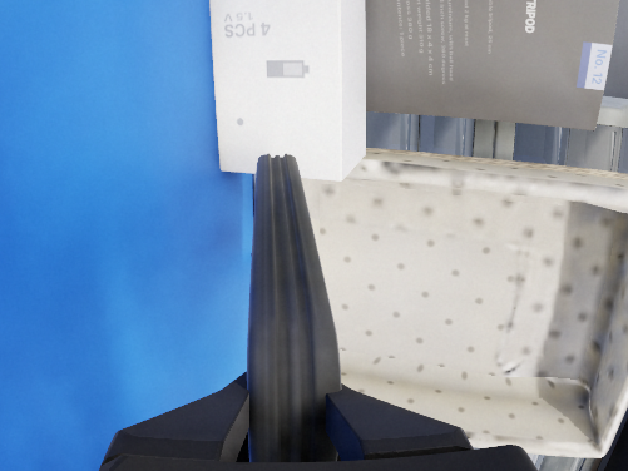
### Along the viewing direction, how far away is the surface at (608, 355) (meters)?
It's roughly 0.39m from the lens.

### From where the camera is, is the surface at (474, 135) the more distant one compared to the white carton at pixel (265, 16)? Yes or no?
yes

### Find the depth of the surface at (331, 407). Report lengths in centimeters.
The surface at (331, 407) sits about 10cm away.

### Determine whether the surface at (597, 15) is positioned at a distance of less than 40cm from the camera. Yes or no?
yes

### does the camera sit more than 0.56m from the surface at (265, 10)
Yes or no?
no

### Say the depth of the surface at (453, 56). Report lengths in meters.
That's 0.36m.

